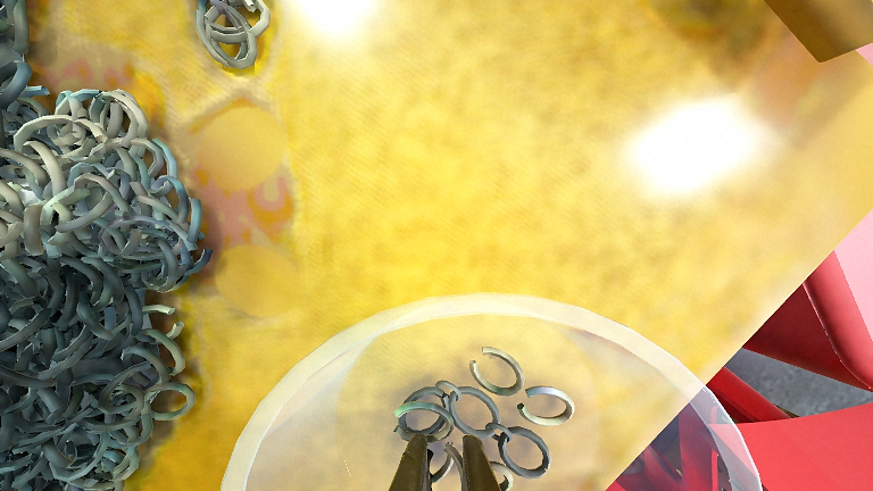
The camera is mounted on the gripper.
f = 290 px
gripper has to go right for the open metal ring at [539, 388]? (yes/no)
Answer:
Yes
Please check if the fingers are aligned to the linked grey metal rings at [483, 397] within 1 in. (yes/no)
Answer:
Yes
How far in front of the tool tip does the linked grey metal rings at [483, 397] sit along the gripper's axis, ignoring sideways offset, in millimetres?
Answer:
11 mm
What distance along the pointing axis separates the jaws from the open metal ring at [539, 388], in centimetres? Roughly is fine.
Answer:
1 cm
